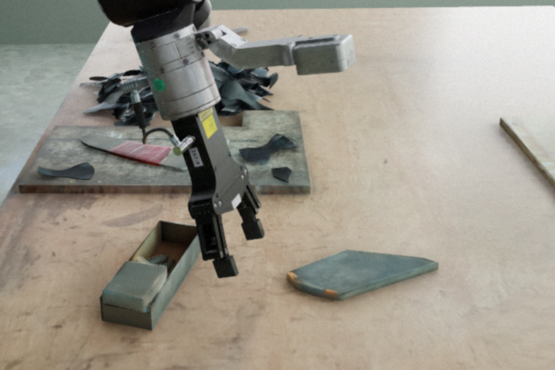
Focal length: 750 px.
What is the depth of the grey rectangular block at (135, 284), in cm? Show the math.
Real span ≈ 5.4 cm
Edges: (111, 279), (159, 290)
Span in pixels = √((159 - 111)² + (290 - 279)²) = 49 px
Distance from the camera = focal length × real span / span in pixels = 750 × 5.4 / 49 = 82.7 cm
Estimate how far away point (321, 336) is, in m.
0.784
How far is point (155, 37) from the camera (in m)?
0.642
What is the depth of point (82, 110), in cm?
139.7
